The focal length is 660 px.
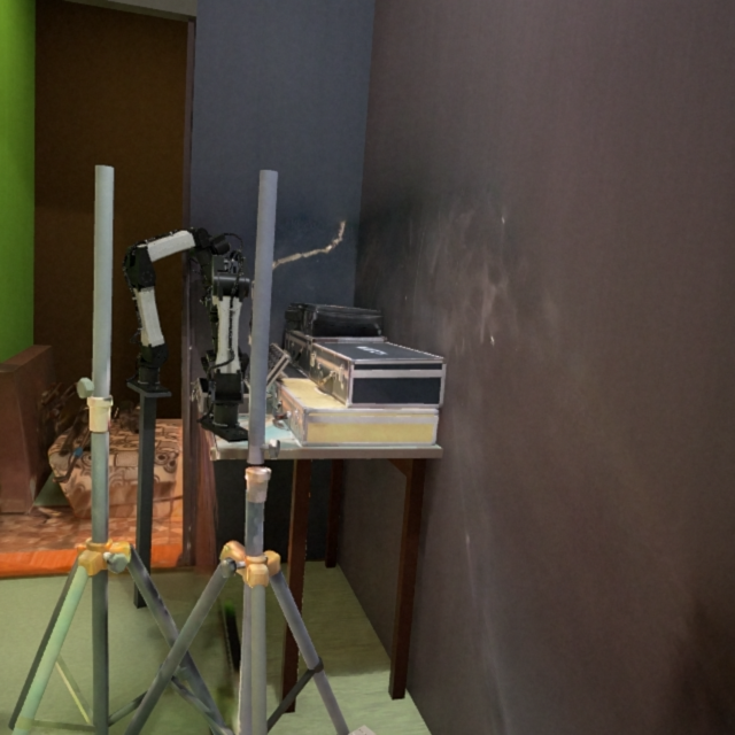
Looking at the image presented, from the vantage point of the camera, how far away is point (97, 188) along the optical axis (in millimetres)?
1353

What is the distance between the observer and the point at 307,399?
1785 millimetres

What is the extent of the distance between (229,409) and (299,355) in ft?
2.066

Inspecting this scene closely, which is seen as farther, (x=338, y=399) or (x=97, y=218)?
(x=338, y=399)

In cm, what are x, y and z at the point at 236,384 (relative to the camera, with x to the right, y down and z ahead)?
(-34.0, 4.3, 171.6)

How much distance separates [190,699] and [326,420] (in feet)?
2.318

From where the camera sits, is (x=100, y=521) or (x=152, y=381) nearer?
(x=100, y=521)

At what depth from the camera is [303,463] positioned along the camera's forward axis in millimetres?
1719

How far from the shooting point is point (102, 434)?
142.4 centimetres

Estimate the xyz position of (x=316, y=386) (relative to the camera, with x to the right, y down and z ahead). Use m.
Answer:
(-0.155, 0.057, 2.004)

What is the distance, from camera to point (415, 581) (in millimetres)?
1864

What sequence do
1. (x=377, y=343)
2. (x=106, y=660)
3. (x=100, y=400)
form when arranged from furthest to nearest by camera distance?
(x=377, y=343)
(x=106, y=660)
(x=100, y=400)

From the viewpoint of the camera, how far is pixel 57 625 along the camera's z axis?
1393 mm

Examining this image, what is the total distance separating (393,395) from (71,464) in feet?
5.960

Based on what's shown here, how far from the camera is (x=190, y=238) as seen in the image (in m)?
2.223

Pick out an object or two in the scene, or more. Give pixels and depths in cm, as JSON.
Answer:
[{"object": "black flight case", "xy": [300, 354], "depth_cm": 229.7}, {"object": "black carry case", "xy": [362, 322], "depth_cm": 221.8}, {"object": "pale yellow case", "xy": [300, 410], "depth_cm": 170.0}, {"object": "silver framed black case", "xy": [418, 384], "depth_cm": 174.0}, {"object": "tripod stand", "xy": [257, 574], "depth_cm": 136.9}]

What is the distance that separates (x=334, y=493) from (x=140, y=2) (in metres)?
1.927

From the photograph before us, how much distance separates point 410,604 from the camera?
1.871 m
